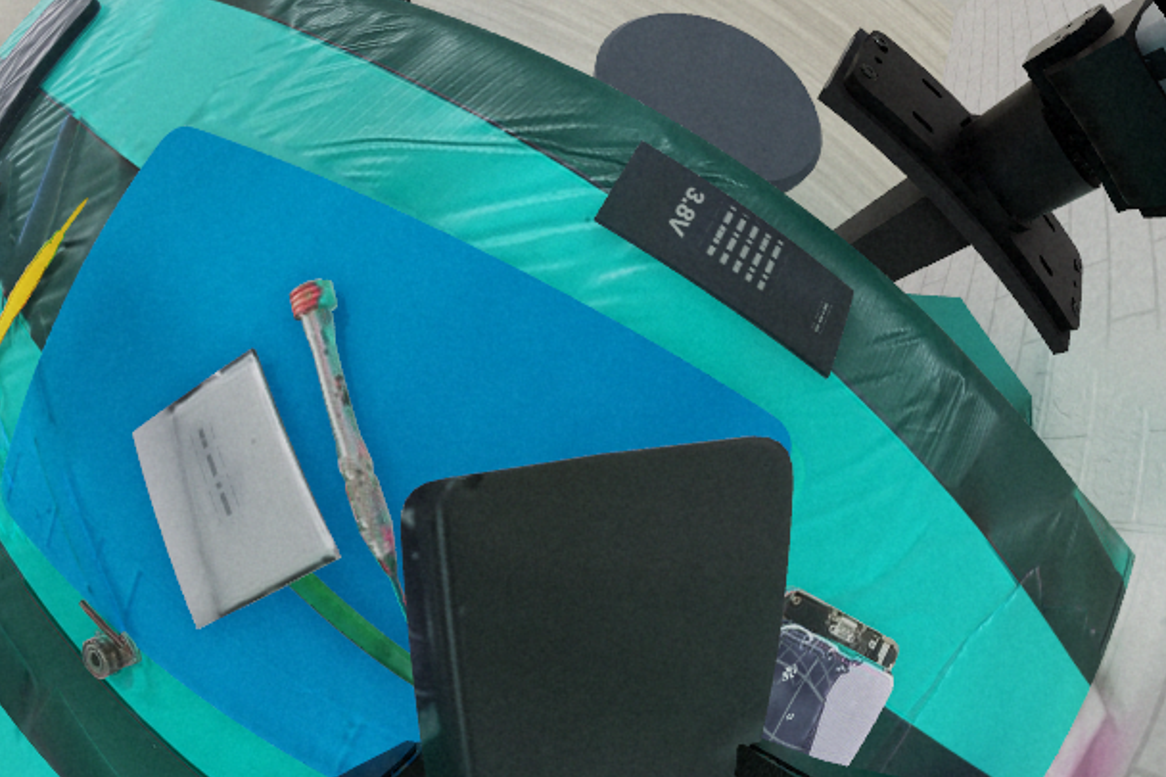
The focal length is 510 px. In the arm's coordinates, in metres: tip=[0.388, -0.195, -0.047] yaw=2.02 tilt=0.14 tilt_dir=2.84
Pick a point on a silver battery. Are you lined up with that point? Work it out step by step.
Silver battery: at (234, 467)
Going straight down, the gripper lands at: (555, 689)
Error right in the image ~ -0.103 m
Error up in the image ~ 0.074 m
Image right, in the arm's axes = (cos(yaw), sin(yaw)) = (cos(2.02), sin(2.02)) = (-0.434, 0.901)
Image up, in the arm's axes = (-sin(yaw), cos(yaw)) = (-0.901, -0.434)
Move = error right * image right + error up * image up = -0.103 * (-0.434, 0.901) + 0.074 * (-0.901, -0.434) = (-0.022, -0.125) m
Goal = tip + move = (0.388, -0.195) + (-0.022, -0.125) = (0.366, -0.320) m
Distance to move = sqrt((-0.022)**2 + (-0.125)**2) = 0.127 m
Lined up (within 0.02 m)? 0.127 >= 0.02, so no
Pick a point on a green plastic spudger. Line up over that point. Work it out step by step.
Green plastic spudger: at (361, 628)
Going straight down, the gripper lands at: (555, 689)
Error right in the image ~ -0.062 m
Error up in the image ~ 0.024 m
Image right, in the arm's axes = (cos(yaw), sin(yaw)) = (cos(2.02), sin(2.02)) = (-0.434, 0.901)
Image up, in the arm's axes = (-sin(yaw), cos(yaw)) = (-0.901, -0.434)
Move = error right * image right + error up * image up = -0.062 * (-0.434, 0.901) + 0.024 * (-0.901, -0.434) = (0.005, -0.066) m
Goal = tip + move = (0.388, -0.195) + (0.005, -0.066) = (0.393, -0.261) m
Distance to move = sqrt(0.005**2 + (-0.066)**2) = 0.066 m
Already lined up (within 0.02 m)? 0.066 >= 0.02, so no
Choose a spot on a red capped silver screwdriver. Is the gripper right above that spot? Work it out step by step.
Red capped silver screwdriver: at (359, 482)
Going straight down, the gripper lands at: (555, 689)
Error right in the image ~ -0.061 m
Error up in the image ~ 0.070 m
Image right, in the arm's axes = (cos(yaw), sin(yaw)) = (cos(2.02), sin(2.02)) = (-0.434, 0.901)
Image up, in the arm's axes = (-sin(yaw), cos(yaw)) = (-0.901, -0.434)
Move = error right * image right + error up * image up = -0.061 * (-0.434, 0.901) + 0.070 * (-0.901, -0.434) = (-0.037, -0.085) m
Goal = tip + move = (0.388, -0.195) + (-0.037, -0.085) = (0.351, -0.280) m
Distance to move = sqrt((-0.037)**2 + (-0.085)**2) = 0.093 m
Lined up (within 0.02 m)? 0.093 >= 0.02, so no
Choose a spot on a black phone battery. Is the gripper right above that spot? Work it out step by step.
Black phone battery: at (687, 227)
Going straight down, the gripper lands at: (555, 689)
Error right in the image ~ 0.049 m
Error up in the image ~ 0.161 m
Image right, in the arm's axes = (cos(yaw), sin(yaw)) = (cos(2.02), sin(2.02)) = (-0.434, 0.901)
Image up, in the arm's axes = (-sin(yaw), cos(yaw)) = (-0.901, -0.434)
Move = error right * image right + error up * image up = 0.049 * (-0.434, 0.901) + 0.161 * (-0.901, -0.434) = (-0.166, -0.026) m
Goal = tip + move = (0.388, -0.195) + (-0.166, -0.026) = (0.222, -0.221) m
Distance to move = sqrt((-0.166)**2 + (-0.026)**2) = 0.168 m
Lined up (within 0.02 m)? 0.168 >= 0.02, so no
